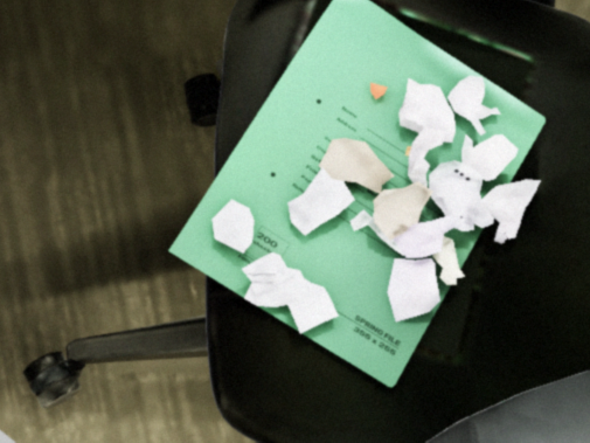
Before the grasp: does the pale pinkish white paper scrap at <403, 289> fit within a 0.06 meters grip aperture? Answer in JSON. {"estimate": true}
In the real world, how wide is the beige paper scrap at <391, 219> (m)? Answer in JSON. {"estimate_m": 0.05}
Wider than 0.029 meters? I mean the white paper scrap at <228, 230>. Answer in JSON. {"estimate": true}
